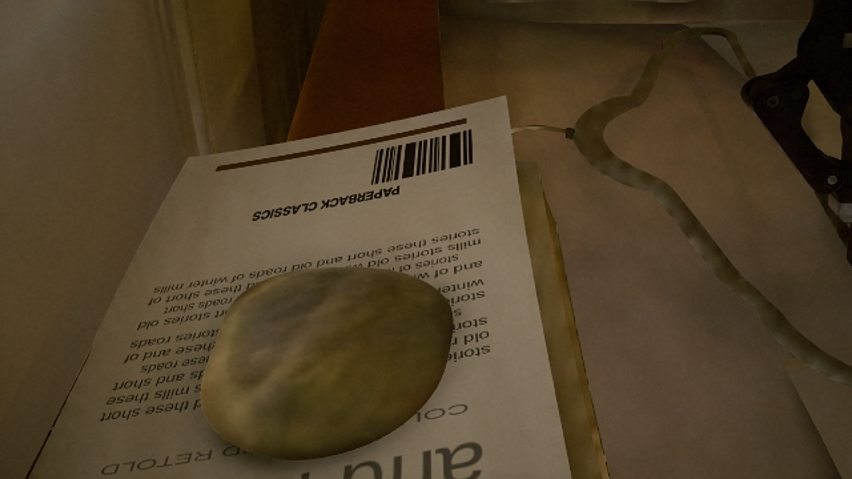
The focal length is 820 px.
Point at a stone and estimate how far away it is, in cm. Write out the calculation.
Pixel: (353, 338)
Opposite edges: (207, 363), (445, 363)
Size in pixels = 445 - 207 = 238 px
True size ≈ 4.8 cm
Depth = focal length × true size / size in pixels = 820 × 4.8 / 238 = 16.5 cm
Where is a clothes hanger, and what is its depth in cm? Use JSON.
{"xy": [595, 123], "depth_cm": 52.3}
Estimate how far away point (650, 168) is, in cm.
54.6
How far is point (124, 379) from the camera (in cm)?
18.5
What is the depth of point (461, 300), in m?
0.18
